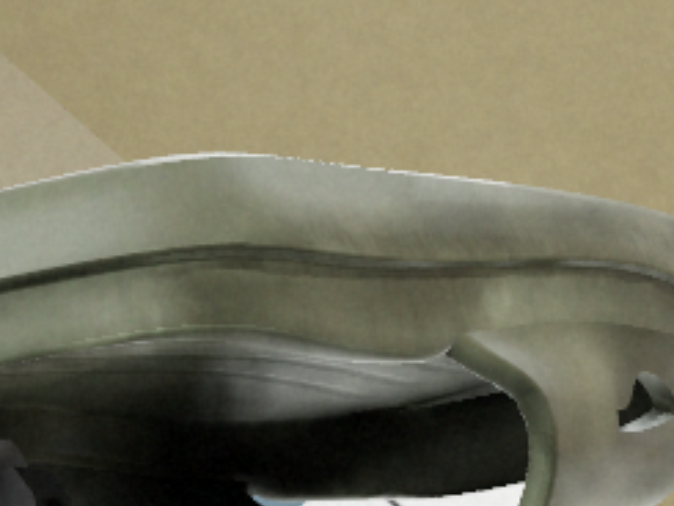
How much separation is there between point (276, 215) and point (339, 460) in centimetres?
22.3

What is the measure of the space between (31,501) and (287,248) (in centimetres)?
9.8

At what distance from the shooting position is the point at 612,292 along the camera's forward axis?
0.77 m

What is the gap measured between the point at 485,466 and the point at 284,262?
22.4cm

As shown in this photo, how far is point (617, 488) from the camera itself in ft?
2.57

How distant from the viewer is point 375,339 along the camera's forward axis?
0.68m

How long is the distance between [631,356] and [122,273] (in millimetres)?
158

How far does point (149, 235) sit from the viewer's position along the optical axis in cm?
63.6

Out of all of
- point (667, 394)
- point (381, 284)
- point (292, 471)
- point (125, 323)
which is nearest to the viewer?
point (125, 323)

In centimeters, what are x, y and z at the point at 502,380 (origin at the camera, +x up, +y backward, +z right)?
(-1.9, -71.9, 2.4)

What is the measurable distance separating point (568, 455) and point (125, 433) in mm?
114

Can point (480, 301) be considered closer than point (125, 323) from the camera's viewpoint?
No

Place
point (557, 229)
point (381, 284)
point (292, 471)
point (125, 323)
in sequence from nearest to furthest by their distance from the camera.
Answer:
point (125, 323) < point (381, 284) < point (557, 229) < point (292, 471)

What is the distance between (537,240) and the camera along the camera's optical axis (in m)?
0.74

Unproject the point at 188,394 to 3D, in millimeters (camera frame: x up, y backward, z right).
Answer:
(-24, -823, -25)

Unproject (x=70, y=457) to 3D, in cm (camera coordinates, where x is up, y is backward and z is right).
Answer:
(-3.3, -80.0, -4.3)

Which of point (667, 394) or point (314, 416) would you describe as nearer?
point (667, 394)

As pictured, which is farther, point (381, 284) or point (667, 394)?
point (667, 394)

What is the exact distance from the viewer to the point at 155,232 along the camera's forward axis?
63.7 centimetres

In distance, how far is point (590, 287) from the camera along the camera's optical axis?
0.76 m

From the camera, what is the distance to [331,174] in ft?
2.23

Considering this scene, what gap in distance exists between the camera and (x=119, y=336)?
638 mm

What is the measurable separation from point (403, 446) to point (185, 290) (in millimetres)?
237
